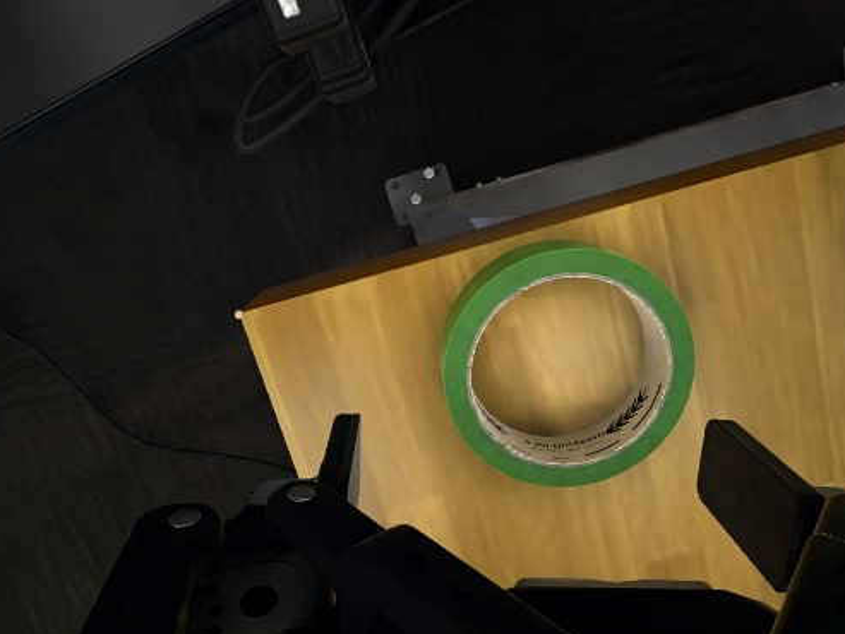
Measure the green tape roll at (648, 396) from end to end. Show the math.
Physical size ~ 9.9 cm
Edges: (440, 363), (695, 363)
Size in the image = 695 - 440 = 255 px
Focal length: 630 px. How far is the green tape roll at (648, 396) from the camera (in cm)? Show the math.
Depth = focal length * physical size / size in the image = 630 * 9.9 / 255 = 24.5 cm
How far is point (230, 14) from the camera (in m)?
0.24
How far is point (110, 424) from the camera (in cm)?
103.8
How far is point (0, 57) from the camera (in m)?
0.23
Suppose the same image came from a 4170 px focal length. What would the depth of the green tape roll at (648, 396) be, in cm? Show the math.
Depth = focal length * physical size / size in the image = 4170 * 9.9 / 255 = 161.9 cm
